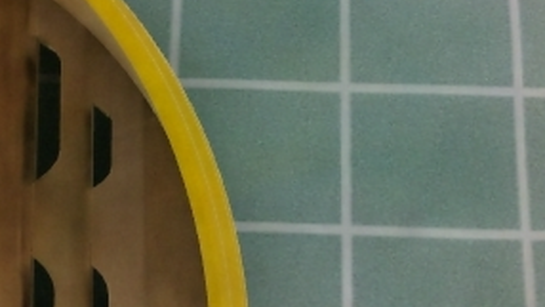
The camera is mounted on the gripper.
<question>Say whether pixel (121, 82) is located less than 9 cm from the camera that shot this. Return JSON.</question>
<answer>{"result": false}</answer>
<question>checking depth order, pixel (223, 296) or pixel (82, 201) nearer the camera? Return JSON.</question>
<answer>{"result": "pixel (223, 296)"}</answer>
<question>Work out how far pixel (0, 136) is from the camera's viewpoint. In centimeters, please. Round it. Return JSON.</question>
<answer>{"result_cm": 17}</answer>
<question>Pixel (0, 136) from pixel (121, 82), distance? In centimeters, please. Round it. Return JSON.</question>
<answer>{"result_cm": 3}</answer>
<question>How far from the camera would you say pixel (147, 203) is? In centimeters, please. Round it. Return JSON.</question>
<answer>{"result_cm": 17}</answer>
